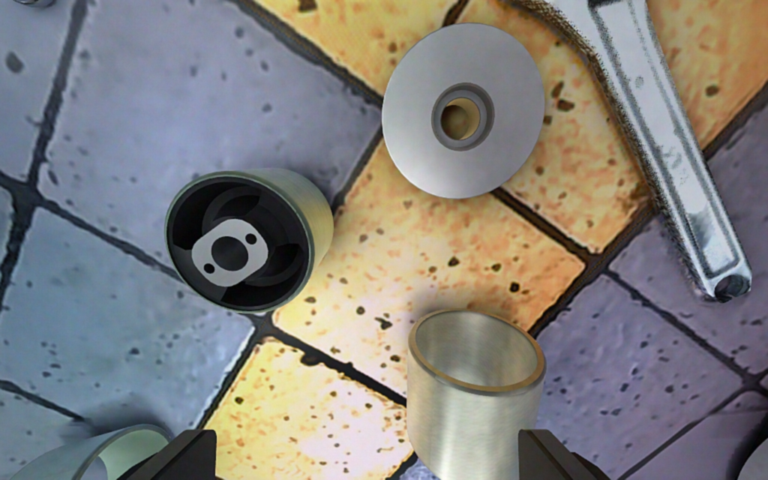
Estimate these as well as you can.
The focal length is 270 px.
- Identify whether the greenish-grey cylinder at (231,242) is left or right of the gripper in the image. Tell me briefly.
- Left.
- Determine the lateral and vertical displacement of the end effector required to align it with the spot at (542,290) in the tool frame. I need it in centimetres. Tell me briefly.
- Shift 10.6cm right and 3.7cm up.
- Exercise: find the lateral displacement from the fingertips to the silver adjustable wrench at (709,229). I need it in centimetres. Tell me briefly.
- Probably 18.8cm right.
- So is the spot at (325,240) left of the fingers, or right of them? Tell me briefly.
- Left for the spot at (325,240).
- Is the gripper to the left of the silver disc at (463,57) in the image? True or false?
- True.
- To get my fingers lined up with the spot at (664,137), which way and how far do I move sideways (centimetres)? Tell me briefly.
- 14.9cm right, more or less.
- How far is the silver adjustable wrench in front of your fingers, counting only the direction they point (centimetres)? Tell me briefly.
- Roughly 6.6cm.
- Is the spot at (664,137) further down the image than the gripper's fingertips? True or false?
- False.
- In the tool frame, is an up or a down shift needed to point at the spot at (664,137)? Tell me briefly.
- Shift up.
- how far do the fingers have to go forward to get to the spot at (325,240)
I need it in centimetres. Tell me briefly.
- Roughly 4.7cm.
